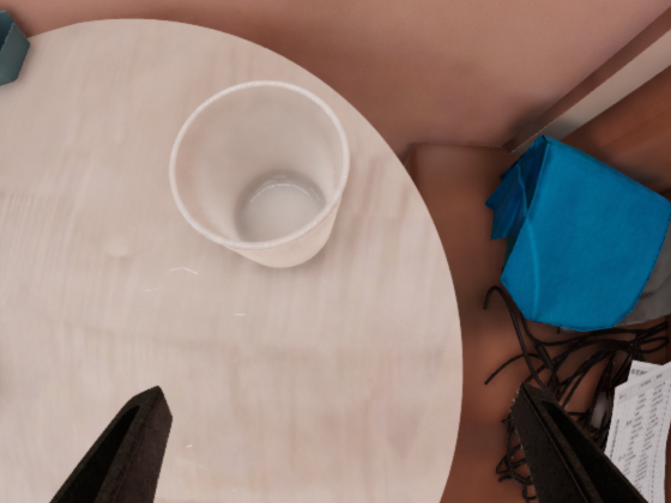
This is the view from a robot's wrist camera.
the spot at pixel column 624, row 159 to the white cup without handle near column 246, row 158 straight line (mm):
510
the spot at pixel column 633, row 50 to the black cables near column 638, row 357 straight line (mm):
508
the spot at pixel column 156, row 108 to the blue cloth bag near column 567, row 232 straight line (mm):
488
the spot at pixel column 303, row 408 to the spot at pixel column 379, row 344 straight line (mm):
62
the spot at pixel column 274, row 490 to the spot at pixel column 381, row 398 straight line (mm):
94
